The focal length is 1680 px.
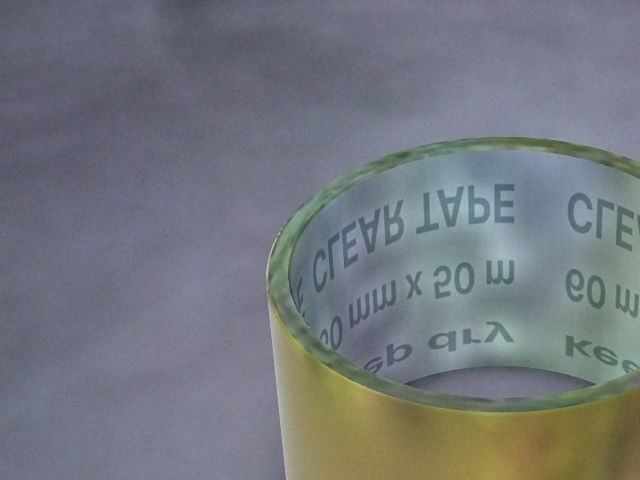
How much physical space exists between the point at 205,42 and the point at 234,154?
67mm

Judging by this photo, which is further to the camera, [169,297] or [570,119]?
[570,119]

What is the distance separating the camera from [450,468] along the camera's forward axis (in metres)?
0.289

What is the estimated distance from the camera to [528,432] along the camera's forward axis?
28.2 centimetres

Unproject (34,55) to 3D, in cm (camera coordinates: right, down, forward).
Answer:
(-8.8, -5.7, 51.7)

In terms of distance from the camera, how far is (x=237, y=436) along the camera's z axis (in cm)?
36.7

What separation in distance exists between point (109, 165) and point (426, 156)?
5.51 inches

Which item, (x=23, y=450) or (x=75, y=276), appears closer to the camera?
(x=23, y=450)

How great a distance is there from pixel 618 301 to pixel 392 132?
12.6 cm

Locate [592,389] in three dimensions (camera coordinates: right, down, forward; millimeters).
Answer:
(46, 25, 283)

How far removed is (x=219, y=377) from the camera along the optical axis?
38.4cm

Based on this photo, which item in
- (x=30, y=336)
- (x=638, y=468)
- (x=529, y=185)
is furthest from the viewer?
(x=30, y=336)

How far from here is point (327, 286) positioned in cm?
34.5

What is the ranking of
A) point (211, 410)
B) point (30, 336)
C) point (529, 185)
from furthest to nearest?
point (30, 336)
point (211, 410)
point (529, 185)

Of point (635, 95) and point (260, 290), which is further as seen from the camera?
point (635, 95)

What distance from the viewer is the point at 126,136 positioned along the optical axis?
474mm

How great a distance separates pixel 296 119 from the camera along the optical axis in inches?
18.73

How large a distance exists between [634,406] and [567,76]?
21.6cm

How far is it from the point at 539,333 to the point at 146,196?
125 mm

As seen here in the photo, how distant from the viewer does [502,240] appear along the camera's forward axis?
361mm

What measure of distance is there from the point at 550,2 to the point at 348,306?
202 millimetres

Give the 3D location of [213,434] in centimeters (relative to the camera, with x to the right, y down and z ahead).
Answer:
(-2.3, 4.3, 36.8)

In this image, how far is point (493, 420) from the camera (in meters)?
0.281
